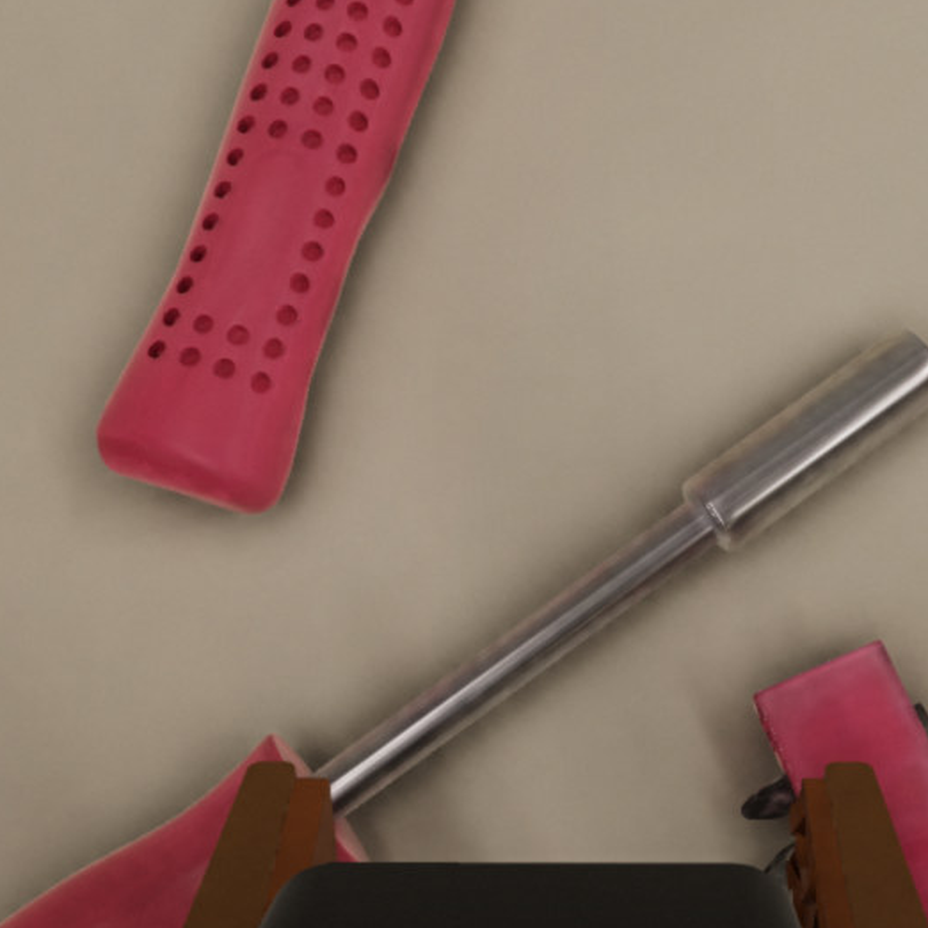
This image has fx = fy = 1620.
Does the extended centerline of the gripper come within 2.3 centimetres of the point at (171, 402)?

No

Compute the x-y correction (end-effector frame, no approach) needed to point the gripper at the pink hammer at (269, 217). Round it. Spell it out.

Four centimetres to the left, then three centimetres up

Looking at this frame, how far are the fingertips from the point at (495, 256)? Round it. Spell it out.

Nine centimetres

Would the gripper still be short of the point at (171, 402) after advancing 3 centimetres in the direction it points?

Yes

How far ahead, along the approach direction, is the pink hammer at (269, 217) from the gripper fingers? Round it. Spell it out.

Eight centimetres

